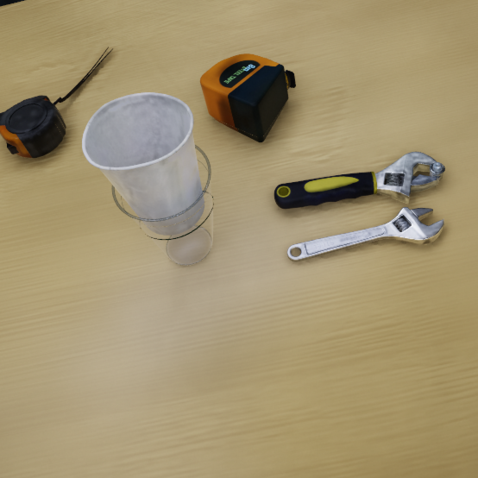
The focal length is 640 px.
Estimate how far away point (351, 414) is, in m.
0.529
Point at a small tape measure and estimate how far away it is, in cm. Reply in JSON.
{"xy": [30, 136], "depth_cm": 72.3}
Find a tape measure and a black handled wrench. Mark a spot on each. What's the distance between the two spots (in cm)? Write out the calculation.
Tape measure: pixel (251, 95), depth ≈ 67.0 cm
Black handled wrench: pixel (293, 191), depth ≈ 63.9 cm
Difference across the image ≈ 11.1 cm
Depth difference = 67.0 - 63.9 = 3.1 cm
Distance = √(difference across the image² + depth difference²) = √(11.1² + 3.1²) = 11.5 cm
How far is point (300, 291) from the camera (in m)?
0.599
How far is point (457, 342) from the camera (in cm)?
54.8
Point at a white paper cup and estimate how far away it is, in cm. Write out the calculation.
Position in the image: (144, 132)
Edges: (90, 163), (195, 150)
Size in pixels = √((195 - 90)² + (163 - 150)²) = 106 px
Actual size ≈ 8.4 cm
Depth = focal length · actual size / size in pixels = 640 · 8.4 / 106 = 50.7 cm
